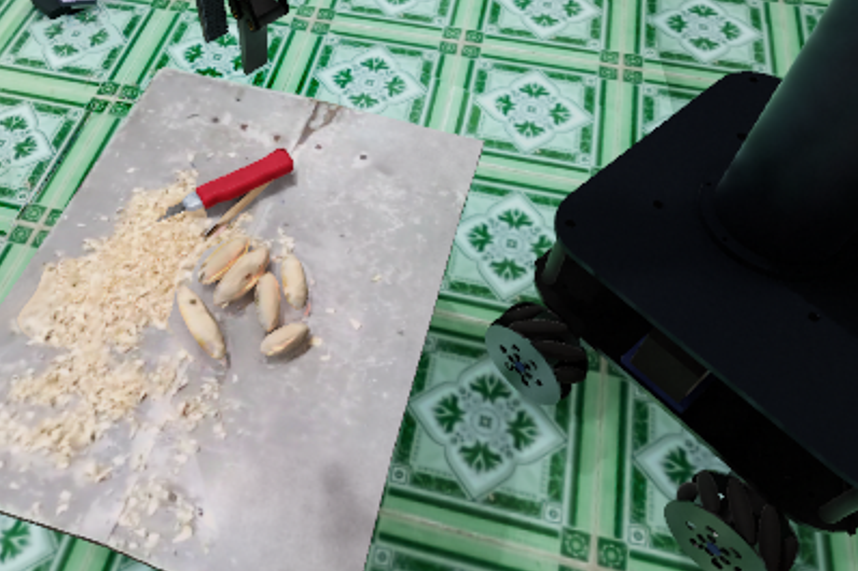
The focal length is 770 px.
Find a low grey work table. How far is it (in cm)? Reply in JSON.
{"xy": [279, 472], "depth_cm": 80.3}
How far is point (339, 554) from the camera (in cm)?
75.3
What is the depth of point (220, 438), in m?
0.826
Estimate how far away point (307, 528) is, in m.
0.769
